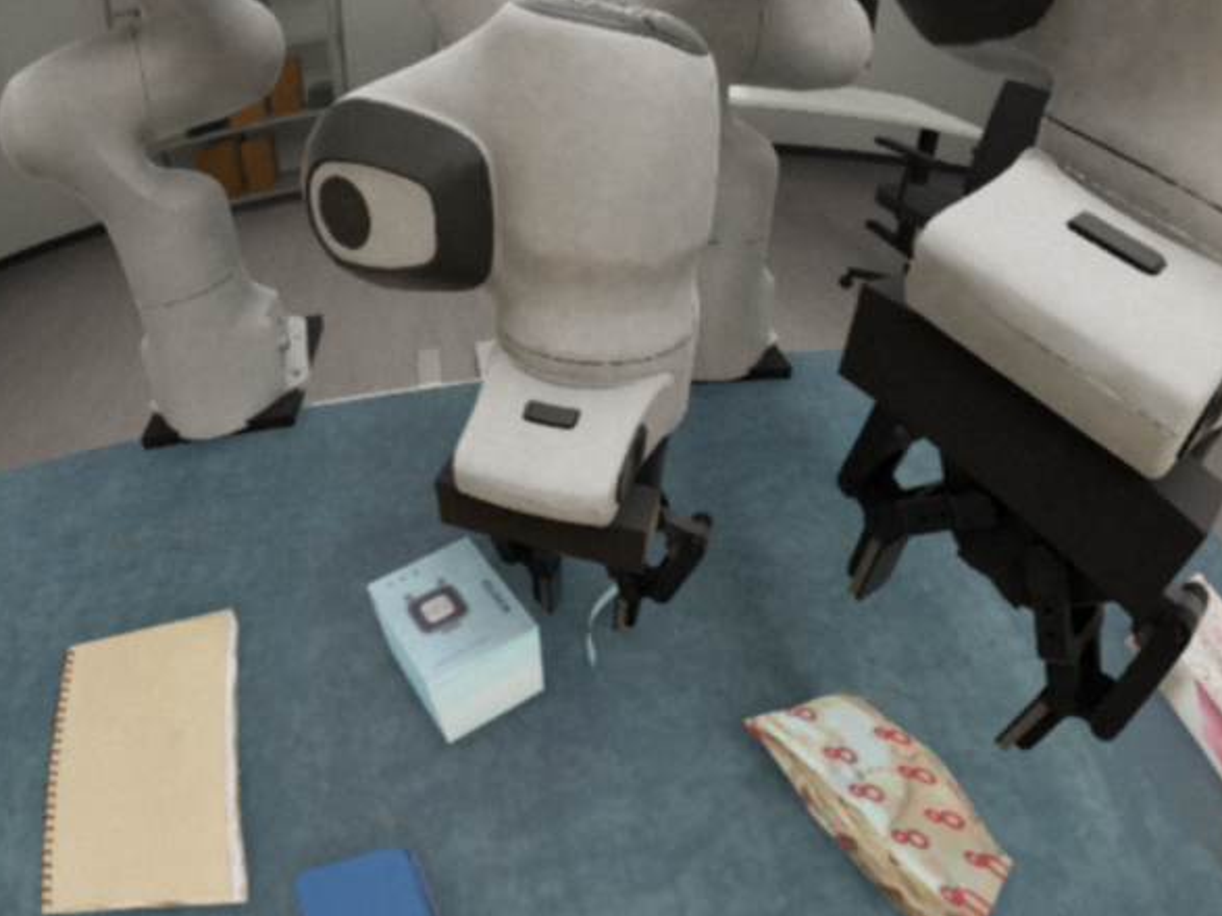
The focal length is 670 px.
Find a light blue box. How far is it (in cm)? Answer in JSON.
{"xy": [465, 675], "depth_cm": 34.2}
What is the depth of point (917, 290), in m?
0.115
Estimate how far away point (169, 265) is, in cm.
44.8
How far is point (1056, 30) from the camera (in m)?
0.106
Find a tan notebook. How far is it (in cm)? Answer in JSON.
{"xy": [165, 696], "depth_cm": 37.1}
